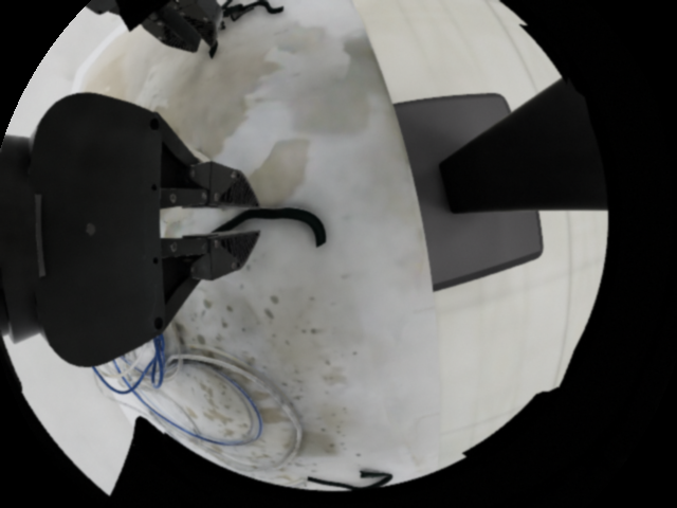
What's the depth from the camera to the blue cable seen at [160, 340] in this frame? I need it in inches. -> 9.3 in
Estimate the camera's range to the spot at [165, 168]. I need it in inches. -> 3.5 in
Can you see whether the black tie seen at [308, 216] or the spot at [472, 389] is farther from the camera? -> The spot at [472, 389]
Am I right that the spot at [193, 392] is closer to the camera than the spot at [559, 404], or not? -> Nope
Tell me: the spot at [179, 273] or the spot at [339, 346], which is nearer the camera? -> The spot at [179, 273]
